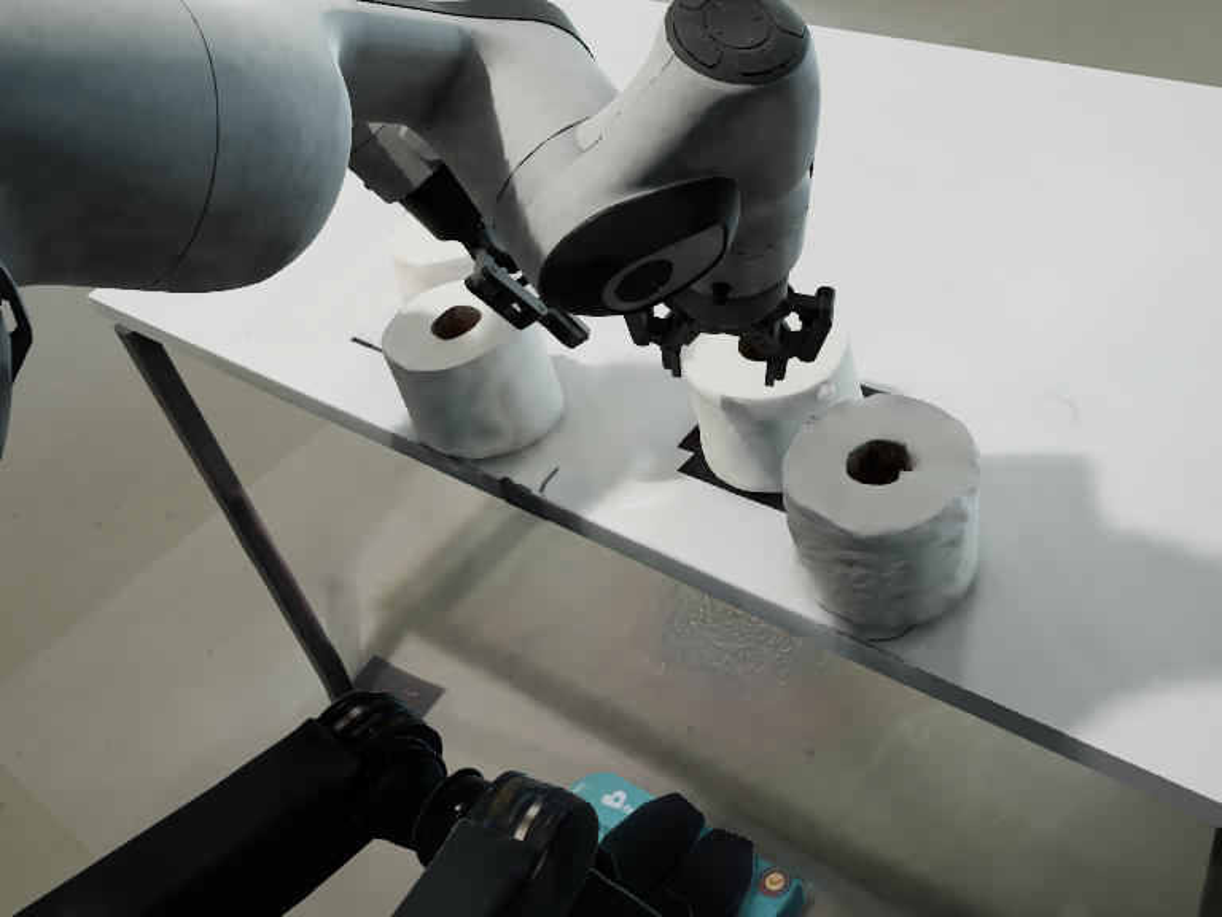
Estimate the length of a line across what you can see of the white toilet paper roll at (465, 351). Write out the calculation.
Physical span ≈ 15.6 cm
Edge pixels: (438, 286), (507, 451)
Apparent span = √((507 − 438)² + (451 − 286)²) = 179 px
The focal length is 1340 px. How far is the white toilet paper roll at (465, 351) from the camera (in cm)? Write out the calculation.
Depth = focal length × physical span ÷ apparent span = 1340 × 15.6 ÷ 179 = 116.8 cm
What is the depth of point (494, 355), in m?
1.077
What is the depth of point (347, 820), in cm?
120.3
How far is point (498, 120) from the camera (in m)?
0.662
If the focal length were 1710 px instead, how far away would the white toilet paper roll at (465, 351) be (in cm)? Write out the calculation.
Depth = focal length × physical span ÷ apparent span = 1710 × 15.6 ÷ 179 = 149.0 cm
